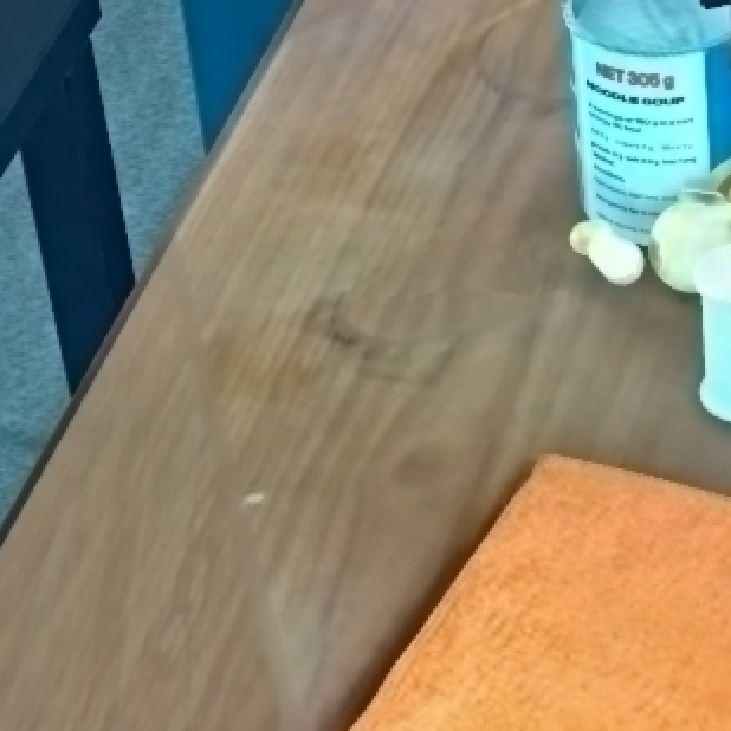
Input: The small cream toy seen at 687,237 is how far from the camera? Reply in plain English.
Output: The camera is separated from the small cream toy seen at 687,237 by 1.17 m.
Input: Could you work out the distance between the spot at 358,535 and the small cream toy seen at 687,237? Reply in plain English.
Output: Measured in 3D, the distance from the spot at 358,535 to the small cream toy seen at 687,237 is 0.15 m.
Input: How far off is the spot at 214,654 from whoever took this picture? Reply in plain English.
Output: The scene depth at the spot at 214,654 is 1.09 m.
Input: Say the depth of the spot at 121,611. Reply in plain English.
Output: The camera is separated from the spot at 121,611 by 1.10 m.
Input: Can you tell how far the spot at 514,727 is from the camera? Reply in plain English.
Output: Seen from the camera, the spot at 514,727 lies at a depth of 1.04 m.
